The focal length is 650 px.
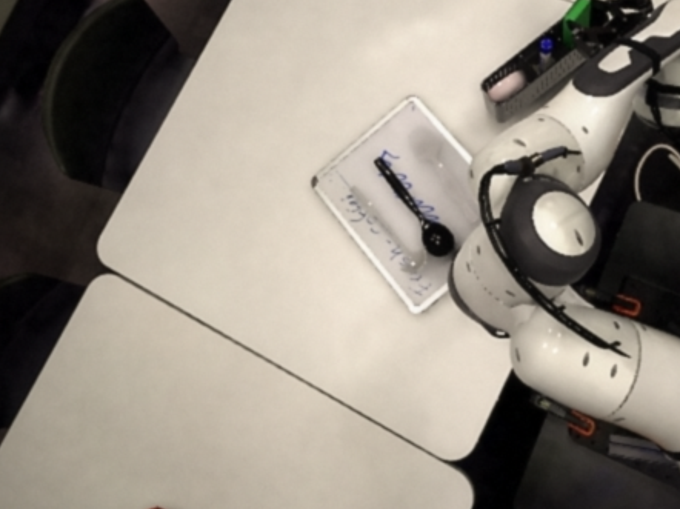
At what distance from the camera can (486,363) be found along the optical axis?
3.902ft

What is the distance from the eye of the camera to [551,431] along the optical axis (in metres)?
1.107

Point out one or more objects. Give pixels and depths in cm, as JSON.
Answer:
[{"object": "black spoon", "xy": [439, 246], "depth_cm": 122.8}]

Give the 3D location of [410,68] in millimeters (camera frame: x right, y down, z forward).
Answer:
(146, -389, 1323)

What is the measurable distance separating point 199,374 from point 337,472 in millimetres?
343

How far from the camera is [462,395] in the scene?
1.194 meters

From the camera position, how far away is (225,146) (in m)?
1.420

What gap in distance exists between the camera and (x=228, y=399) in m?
1.328

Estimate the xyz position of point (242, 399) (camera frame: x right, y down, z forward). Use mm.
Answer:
(-189, 284, 1320)

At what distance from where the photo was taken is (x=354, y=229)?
1292 mm

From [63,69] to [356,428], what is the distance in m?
1.017

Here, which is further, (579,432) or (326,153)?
(326,153)

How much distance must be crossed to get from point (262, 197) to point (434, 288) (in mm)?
417

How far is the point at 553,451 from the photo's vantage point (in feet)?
3.616

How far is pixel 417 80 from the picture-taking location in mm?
1314

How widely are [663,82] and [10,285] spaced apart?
4.379 feet

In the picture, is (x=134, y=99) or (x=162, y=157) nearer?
(x=162, y=157)

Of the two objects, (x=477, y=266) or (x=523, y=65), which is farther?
(x=523, y=65)
